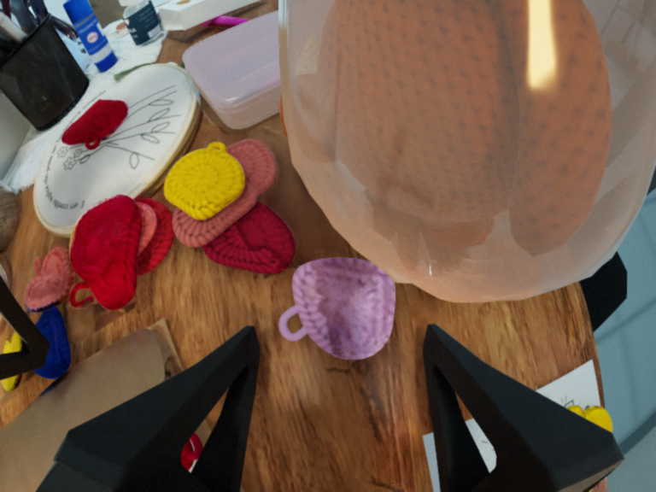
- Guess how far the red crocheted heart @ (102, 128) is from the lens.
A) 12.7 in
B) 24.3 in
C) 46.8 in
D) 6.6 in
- D
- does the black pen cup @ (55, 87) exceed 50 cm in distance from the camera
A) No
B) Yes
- A
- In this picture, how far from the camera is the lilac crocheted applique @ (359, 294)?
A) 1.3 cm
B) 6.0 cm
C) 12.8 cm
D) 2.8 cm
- C
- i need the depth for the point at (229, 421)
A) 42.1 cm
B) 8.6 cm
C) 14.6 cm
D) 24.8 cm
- B
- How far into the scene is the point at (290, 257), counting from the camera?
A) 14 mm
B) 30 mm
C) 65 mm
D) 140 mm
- D
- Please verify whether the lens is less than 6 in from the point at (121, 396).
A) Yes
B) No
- A
